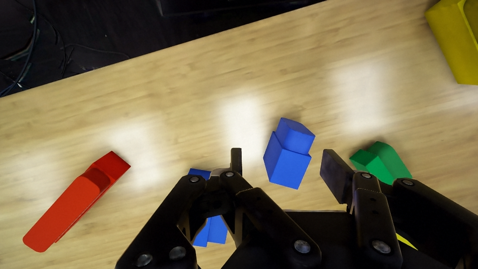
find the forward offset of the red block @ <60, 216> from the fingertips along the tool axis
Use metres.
Around 0.041 metres forward.
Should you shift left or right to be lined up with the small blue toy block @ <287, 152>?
The small blue toy block @ <287, 152>? right.
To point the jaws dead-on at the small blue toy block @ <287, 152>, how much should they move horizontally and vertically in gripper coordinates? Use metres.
The sideways and vertical offset from the gripper's axis to the small blue toy block @ <287, 152> is 0.015 metres to the right and 0.014 metres down.
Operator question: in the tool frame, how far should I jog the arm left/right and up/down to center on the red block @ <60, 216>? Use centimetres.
To line the gripper up with the red block @ <60, 216> in its own frame, it should move 22.9 centimetres to the left and 9.1 centimetres down.
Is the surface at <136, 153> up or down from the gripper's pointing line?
In the gripper's frame, the vertical direction toward the surface at <136, 153> is down.
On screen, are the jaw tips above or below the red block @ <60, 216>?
In the shot, the jaw tips are above the red block @ <60, 216>.
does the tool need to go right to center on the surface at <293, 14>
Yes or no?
Yes.
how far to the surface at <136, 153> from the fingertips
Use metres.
Estimated at 0.199 metres.
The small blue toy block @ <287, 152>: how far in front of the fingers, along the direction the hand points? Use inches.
Looks like 1.6 inches.
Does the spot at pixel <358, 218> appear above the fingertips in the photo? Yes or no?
No.
